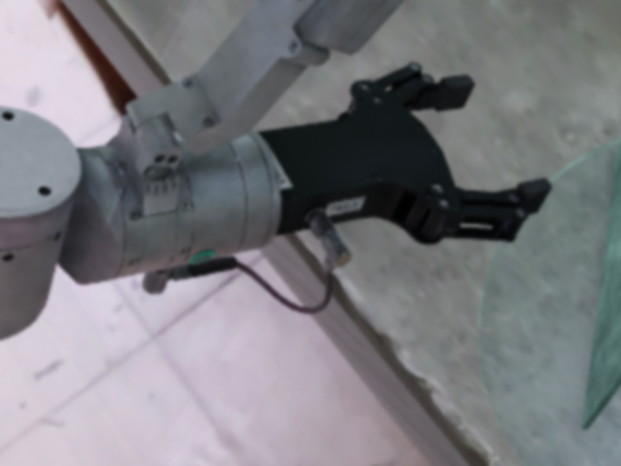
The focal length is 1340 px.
how far apart the spot at 383,84 and the spot at 6,300
Use millimeters. 228 millimetres
Tell me whether the spot at 143,246 is closer to the camera than the spot at 383,84. yep
Okay, the spot at 291,41 versus the spot at 390,122: which one's closer to the camera? the spot at 291,41
distance from camera to the spot at 409,169, in millimeters? 636 millimetres
